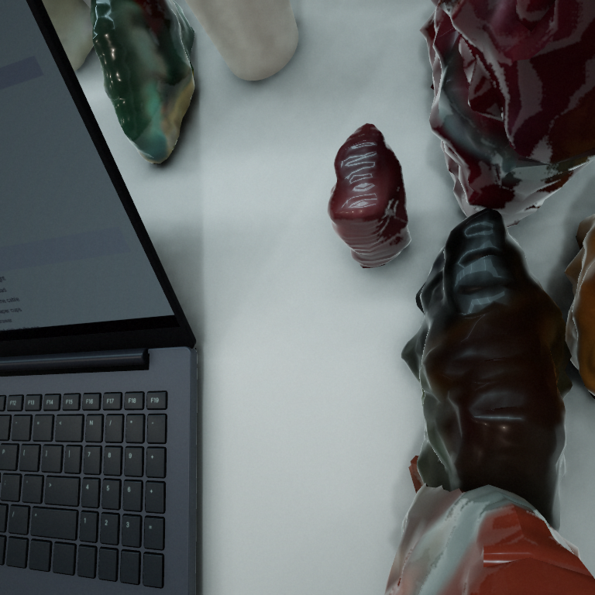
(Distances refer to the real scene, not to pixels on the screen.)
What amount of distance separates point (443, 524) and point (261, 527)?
12.6cm

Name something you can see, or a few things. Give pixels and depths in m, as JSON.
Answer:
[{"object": "dark red packet", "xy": [356, 206], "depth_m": 0.151}, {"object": "dark snack bag", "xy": [473, 353], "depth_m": 0.127}]

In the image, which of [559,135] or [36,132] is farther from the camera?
[36,132]

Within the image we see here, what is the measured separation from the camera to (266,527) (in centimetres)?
19.8

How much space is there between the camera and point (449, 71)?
138 millimetres

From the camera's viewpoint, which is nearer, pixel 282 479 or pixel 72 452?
pixel 282 479

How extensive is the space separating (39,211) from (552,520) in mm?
250

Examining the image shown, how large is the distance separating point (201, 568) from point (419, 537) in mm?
150

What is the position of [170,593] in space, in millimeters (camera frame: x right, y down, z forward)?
(-68, 158, 192)

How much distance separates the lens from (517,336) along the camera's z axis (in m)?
0.125

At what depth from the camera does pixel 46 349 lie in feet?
0.792

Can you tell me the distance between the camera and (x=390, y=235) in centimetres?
17.3

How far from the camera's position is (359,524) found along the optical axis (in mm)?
185

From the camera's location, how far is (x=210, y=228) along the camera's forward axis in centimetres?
23.9

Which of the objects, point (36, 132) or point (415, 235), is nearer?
point (36, 132)

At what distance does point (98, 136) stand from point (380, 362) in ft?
0.570

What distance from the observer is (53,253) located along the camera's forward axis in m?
0.196

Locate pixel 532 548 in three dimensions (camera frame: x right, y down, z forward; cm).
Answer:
(4.9, 5.3, 7.5)
